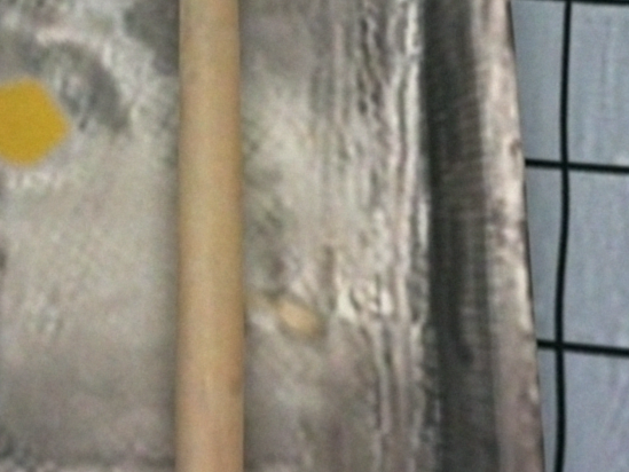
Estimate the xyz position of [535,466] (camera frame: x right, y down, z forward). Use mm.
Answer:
(47, 51, 134)

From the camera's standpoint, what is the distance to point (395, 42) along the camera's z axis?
0.15 metres

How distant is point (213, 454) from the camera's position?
0.10 meters

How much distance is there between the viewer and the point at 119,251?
0.14 m

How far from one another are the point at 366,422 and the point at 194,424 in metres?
0.05

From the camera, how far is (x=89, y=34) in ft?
0.46

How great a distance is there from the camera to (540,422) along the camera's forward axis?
0.14 metres

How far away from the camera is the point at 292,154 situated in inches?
5.81

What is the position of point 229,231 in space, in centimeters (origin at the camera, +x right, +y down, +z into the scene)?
(-1.8, -0.1, 11.4)

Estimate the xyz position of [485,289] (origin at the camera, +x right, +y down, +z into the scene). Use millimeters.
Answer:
(39, 12, 139)

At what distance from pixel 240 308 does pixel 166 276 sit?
34mm

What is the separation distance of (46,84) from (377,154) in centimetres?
9.2

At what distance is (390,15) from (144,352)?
113 mm

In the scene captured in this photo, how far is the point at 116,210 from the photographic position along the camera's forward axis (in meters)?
0.14

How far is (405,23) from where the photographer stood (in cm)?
15.6

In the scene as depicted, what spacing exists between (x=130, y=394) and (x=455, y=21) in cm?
12.7

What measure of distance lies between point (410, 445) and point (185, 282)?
0.07m

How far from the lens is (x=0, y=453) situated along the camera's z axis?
0.13m
